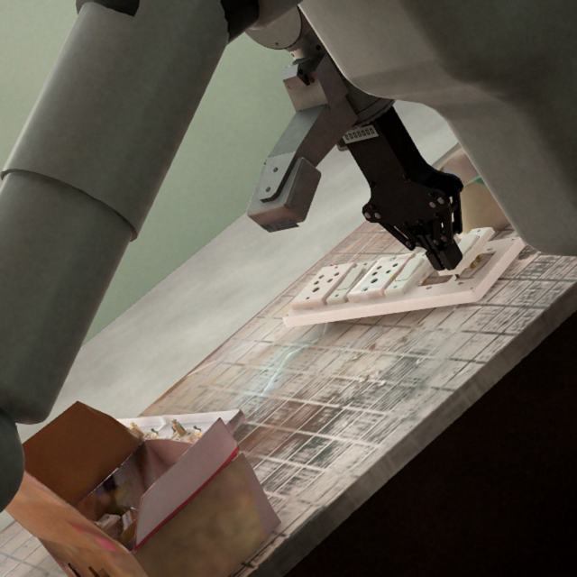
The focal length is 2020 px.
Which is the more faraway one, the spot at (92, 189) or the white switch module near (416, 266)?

the white switch module near (416, 266)

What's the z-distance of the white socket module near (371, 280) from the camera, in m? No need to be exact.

1.7 metres

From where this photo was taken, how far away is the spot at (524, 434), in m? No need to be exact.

2.0 metres

